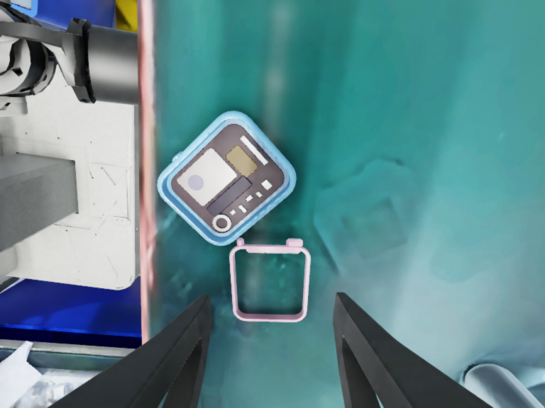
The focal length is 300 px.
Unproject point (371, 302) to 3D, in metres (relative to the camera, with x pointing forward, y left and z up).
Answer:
(0.141, -0.047, -0.047)

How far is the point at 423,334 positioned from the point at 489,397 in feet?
0.12

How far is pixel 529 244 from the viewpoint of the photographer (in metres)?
0.13

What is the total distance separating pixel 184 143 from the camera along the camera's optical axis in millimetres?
119

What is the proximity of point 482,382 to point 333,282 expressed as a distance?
8.8 centimetres

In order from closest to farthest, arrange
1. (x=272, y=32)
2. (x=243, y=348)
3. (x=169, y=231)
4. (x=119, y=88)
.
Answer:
(x=272, y=32)
(x=169, y=231)
(x=243, y=348)
(x=119, y=88)

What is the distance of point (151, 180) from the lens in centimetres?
12.4

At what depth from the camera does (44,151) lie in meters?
0.63

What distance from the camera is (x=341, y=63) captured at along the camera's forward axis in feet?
0.36

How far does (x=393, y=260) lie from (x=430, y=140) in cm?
5.3

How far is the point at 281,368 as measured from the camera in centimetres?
15.5

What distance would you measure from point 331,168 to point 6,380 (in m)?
0.88

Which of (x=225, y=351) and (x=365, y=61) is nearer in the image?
(x=365, y=61)

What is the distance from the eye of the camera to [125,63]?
227 millimetres

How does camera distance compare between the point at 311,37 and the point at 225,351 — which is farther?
the point at 225,351

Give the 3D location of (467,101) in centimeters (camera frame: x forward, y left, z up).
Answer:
(11.2, -7.3, 3.8)

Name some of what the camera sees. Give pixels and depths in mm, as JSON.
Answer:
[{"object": "blue watch case", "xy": [212, 195], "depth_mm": 118}]

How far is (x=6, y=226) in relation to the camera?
0.49m
